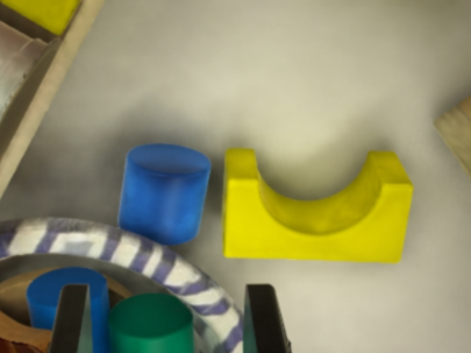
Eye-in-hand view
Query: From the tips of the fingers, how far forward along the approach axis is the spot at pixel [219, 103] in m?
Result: 0.108
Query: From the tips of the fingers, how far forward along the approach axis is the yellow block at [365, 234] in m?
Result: 0.077
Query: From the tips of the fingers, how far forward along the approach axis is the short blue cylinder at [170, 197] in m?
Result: 0.081
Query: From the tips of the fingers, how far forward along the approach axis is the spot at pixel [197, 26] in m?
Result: 0.108
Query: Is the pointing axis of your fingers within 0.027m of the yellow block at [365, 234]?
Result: No.
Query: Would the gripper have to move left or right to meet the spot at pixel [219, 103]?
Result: right
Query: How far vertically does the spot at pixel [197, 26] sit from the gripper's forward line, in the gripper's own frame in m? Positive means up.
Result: +0.045
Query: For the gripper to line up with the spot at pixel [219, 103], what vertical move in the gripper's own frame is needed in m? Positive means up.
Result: +0.019
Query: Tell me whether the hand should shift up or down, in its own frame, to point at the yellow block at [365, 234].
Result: down
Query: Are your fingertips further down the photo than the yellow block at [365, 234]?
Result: Yes.
